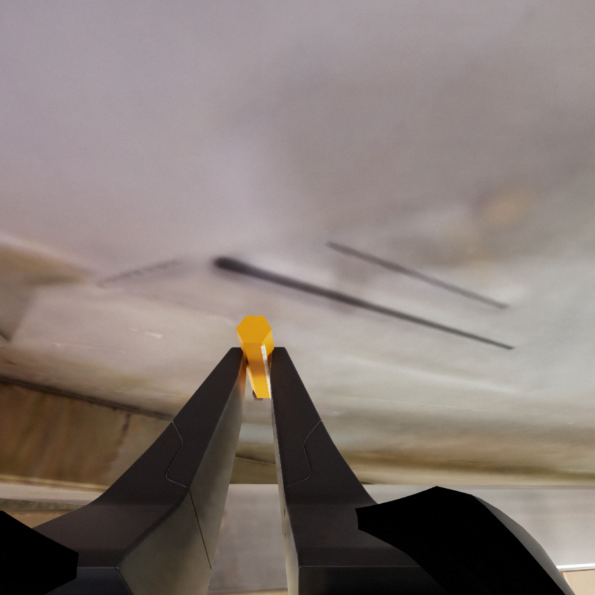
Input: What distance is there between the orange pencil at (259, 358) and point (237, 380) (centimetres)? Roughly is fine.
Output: 1
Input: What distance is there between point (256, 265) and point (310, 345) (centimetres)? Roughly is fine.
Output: 6
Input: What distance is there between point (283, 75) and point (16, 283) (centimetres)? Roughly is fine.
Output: 12
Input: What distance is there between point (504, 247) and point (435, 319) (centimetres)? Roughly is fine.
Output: 5
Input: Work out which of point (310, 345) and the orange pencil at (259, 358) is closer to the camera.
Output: orange pencil at (259, 358)
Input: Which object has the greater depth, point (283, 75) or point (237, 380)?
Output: point (237, 380)
